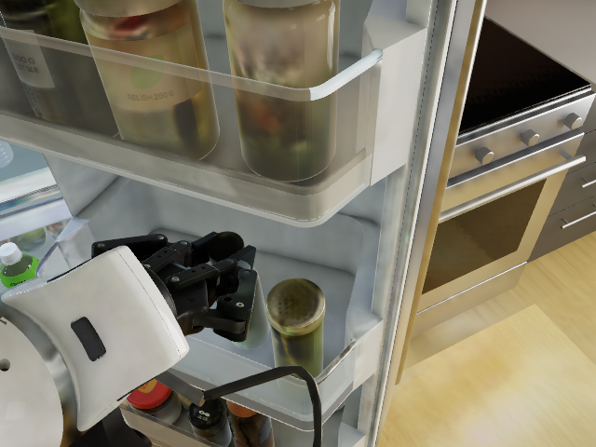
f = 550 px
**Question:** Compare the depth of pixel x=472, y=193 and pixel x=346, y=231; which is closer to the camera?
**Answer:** pixel x=346, y=231

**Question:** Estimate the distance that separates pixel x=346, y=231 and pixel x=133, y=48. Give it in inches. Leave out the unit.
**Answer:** 14.5

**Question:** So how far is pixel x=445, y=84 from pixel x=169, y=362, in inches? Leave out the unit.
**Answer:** 9.8

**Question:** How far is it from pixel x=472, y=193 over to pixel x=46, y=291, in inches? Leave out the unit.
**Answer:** 53.0

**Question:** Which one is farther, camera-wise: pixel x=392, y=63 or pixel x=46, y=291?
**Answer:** pixel x=392, y=63

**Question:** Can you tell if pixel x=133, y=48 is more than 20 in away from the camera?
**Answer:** no

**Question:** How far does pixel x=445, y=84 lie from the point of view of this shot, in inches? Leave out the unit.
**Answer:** 14.4

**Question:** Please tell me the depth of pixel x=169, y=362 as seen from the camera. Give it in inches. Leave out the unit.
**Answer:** 10.2

